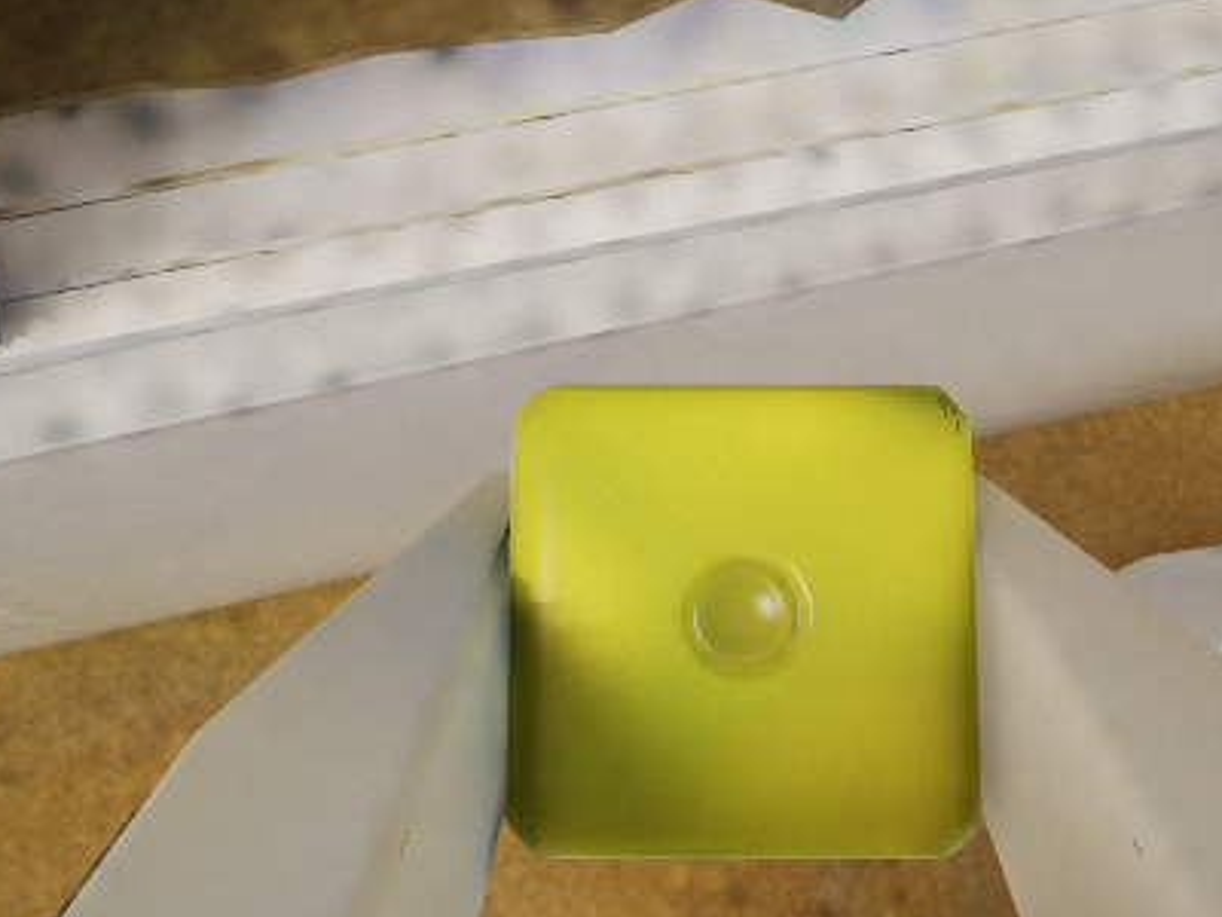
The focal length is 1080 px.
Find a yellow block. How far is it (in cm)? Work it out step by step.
Pixel: (814, 530)
Opposite edges: (743, 385), (743, 858)
Size in pixels = 858 − 385 = 473 px
Real size ≈ 3.4 cm
Depth = focal length × real size / size in pixels = 1080 × 3.4 / 473 = 7.8 cm
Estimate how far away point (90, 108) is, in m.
0.18
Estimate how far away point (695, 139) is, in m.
0.18
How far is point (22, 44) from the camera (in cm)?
18.3
